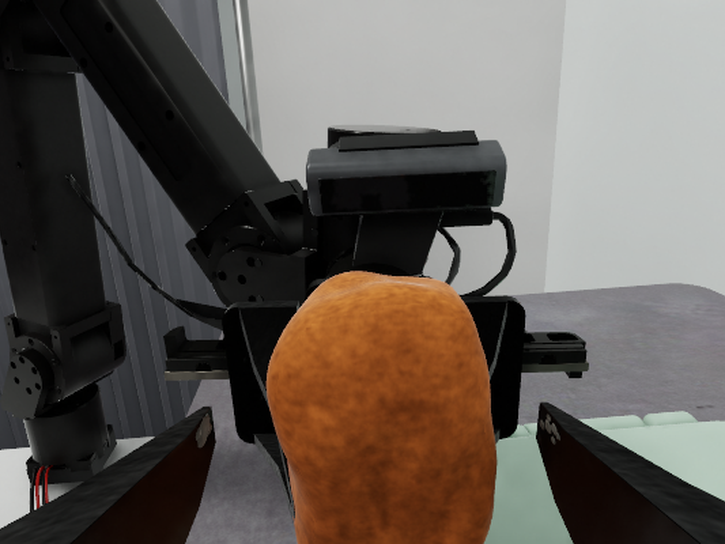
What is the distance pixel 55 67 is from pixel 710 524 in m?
0.425

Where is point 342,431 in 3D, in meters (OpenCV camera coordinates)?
(-0.004, 0.033, 0.108)

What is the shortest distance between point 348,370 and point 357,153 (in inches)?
5.52

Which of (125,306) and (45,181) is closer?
(45,181)

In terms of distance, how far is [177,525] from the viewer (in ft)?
0.342

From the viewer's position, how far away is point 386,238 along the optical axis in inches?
9.59

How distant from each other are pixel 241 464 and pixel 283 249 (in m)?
0.278

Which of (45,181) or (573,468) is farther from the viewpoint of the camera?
(45,181)

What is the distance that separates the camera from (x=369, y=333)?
0.352 feet

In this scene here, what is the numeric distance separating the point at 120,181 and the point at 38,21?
2.479 feet

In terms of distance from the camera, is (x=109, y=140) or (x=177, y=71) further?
(x=109, y=140)

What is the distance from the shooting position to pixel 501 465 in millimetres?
336

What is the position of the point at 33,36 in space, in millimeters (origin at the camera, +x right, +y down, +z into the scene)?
(-218, -156, 349)

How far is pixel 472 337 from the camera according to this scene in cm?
11.3

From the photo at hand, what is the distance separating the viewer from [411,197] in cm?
22.5

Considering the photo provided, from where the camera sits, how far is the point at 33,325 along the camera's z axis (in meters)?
0.413

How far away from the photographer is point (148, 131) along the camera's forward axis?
313mm

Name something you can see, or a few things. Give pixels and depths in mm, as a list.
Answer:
- orange brown food (385, 448): 109 mm
